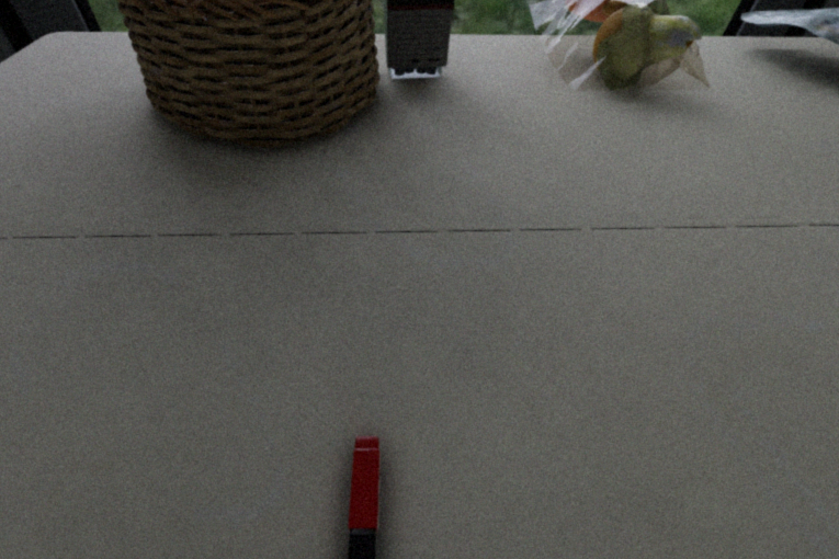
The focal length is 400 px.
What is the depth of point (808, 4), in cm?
113.9
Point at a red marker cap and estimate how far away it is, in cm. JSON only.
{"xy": [359, 515], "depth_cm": 14.5}
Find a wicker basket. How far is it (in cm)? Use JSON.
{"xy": [296, 57], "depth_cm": 29.0}
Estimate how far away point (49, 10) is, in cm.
105.5
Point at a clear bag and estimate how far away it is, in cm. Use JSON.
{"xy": [657, 46], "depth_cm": 38.3}
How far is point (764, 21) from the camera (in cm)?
47.2
